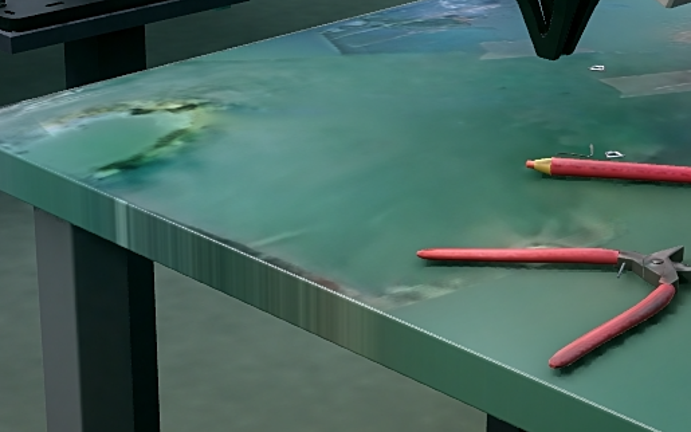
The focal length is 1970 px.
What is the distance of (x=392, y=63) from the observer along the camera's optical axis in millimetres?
1327

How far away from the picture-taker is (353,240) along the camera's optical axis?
102.8 cm

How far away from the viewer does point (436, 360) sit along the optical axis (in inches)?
36.18

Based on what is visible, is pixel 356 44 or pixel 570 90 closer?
pixel 570 90

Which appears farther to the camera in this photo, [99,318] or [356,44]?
[356,44]

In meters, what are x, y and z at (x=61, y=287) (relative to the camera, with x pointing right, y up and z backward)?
(-0.170, -0.043, -1.177)

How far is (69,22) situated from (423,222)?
0.413 m

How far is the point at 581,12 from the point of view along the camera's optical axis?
3.945 ft

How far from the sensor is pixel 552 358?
877mm

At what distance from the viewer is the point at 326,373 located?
8.166ft

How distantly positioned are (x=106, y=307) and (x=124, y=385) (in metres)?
0.056

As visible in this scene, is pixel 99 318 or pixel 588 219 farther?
pixel 99 318

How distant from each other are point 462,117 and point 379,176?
0.392 feet

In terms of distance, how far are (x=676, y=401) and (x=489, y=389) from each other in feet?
0.296

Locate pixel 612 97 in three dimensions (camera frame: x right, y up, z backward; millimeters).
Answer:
(171, 76, -1257)

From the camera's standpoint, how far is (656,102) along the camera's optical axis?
1247 mm

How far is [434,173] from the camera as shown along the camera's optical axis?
3.686 feet
